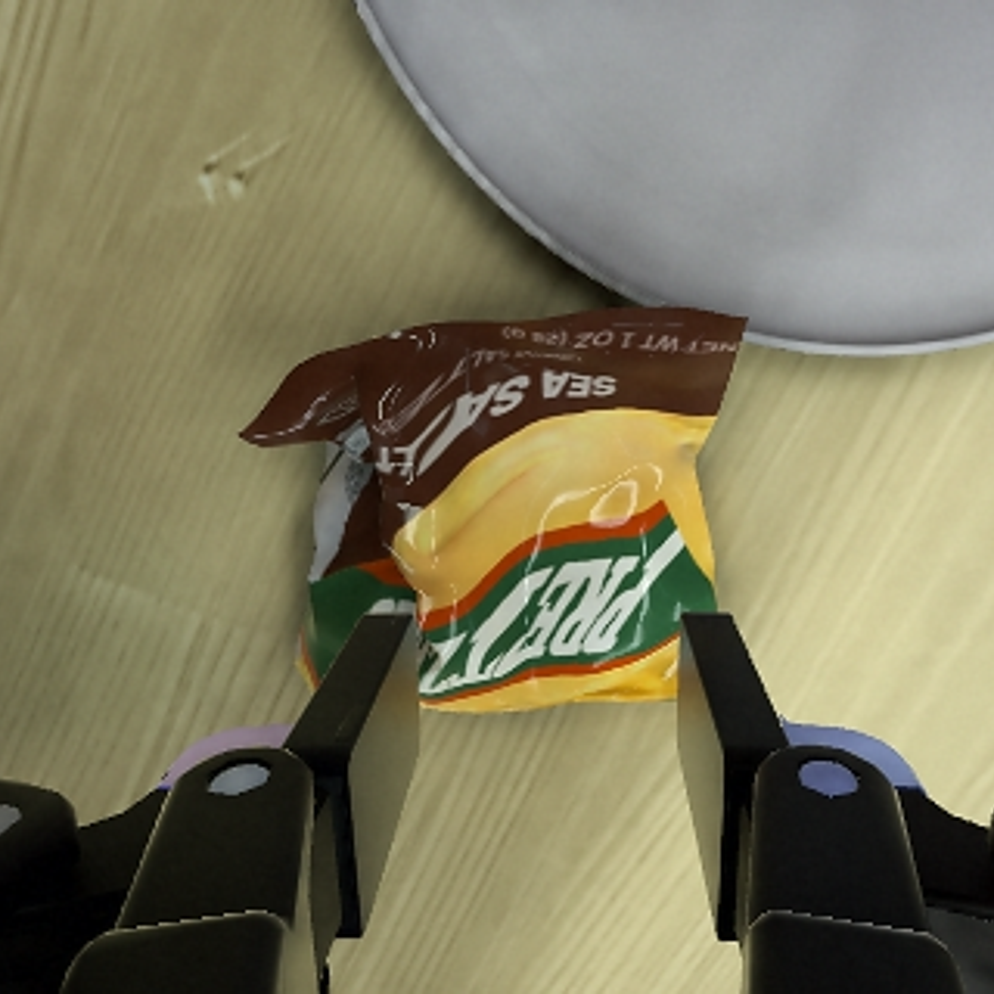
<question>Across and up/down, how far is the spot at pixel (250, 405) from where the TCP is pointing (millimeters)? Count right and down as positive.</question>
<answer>-81, -21</answer>
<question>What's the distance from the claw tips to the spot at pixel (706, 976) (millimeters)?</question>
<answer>205</answer>
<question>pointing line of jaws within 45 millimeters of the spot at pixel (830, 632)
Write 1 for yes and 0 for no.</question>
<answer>0</answer>
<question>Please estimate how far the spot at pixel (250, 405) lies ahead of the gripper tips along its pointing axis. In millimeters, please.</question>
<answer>116</answer>
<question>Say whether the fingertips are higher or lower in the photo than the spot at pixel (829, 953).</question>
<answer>higher</answer>
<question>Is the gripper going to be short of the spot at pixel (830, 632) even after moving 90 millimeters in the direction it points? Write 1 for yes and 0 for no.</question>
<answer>1</answer>
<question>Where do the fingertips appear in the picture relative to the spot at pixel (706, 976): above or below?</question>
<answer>above</answer>
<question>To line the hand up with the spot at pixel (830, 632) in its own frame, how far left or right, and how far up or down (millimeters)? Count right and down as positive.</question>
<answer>78, 44</answer>
